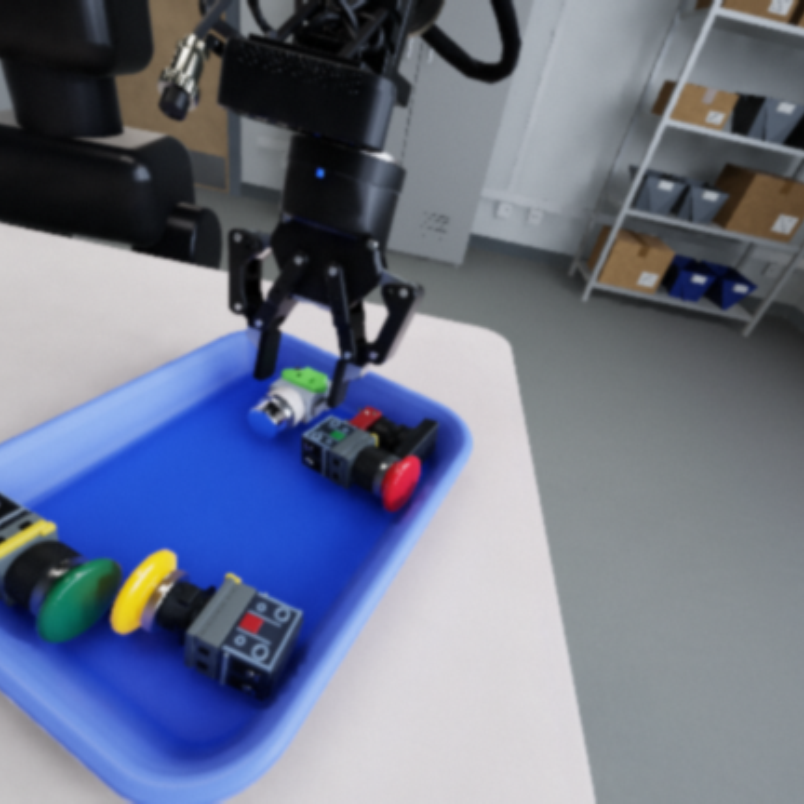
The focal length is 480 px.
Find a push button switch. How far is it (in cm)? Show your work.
Location: (224, 644)
Edge pixels: (128, 580), (288, 660)
Size in the image = sqrt((288 - 128)^2 + (660 - 580)^2) = 179 px
Physical size: about 7.8 cm
Depth = focal length * physical size / size in the image = 480 * 7.8 / 179 = 20.9 cm
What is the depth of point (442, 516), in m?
0.329
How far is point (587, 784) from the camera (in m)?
0.219
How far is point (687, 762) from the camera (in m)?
0.932
